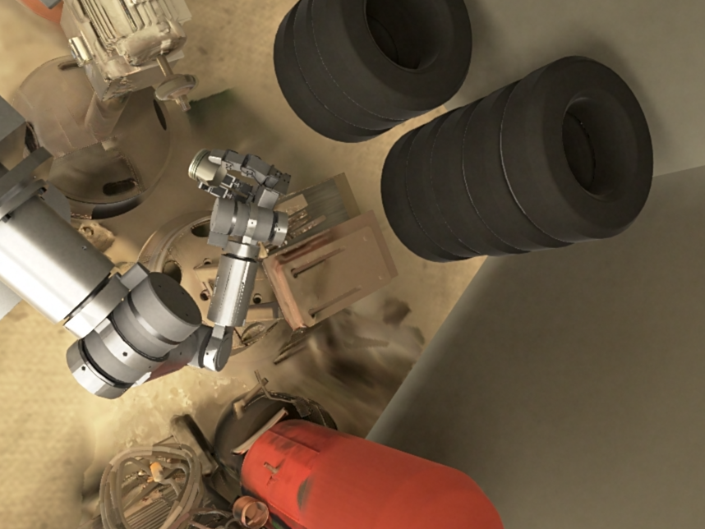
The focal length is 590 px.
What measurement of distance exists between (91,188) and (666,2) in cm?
224.5

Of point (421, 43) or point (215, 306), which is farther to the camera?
point (421, 43)

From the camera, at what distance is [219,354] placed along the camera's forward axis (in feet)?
3.267

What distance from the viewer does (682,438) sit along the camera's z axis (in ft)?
5.839

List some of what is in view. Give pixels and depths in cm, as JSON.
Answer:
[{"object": "silver metal engine piston", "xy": [202, 169], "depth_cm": 119.4}, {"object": "brown metal box", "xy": [359, 256], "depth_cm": 166.9}]

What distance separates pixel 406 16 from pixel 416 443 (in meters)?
1.952

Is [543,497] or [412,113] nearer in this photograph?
[543,497]

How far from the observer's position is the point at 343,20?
7.509 ft

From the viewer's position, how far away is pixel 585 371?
2.242 metres

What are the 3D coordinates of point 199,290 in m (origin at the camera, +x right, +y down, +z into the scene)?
(-0.586, 0.099, 2.244)

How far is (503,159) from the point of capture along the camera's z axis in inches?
91.18

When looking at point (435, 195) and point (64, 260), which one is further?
point (435, 195)

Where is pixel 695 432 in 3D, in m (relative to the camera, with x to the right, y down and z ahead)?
(1.012, 0.496, 1.765)

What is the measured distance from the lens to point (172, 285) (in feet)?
2.536

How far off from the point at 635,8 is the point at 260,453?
2193 millimetres

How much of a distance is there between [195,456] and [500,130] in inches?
66.94

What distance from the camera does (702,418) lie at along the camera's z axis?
1.784m

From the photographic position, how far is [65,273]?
2.243 feet
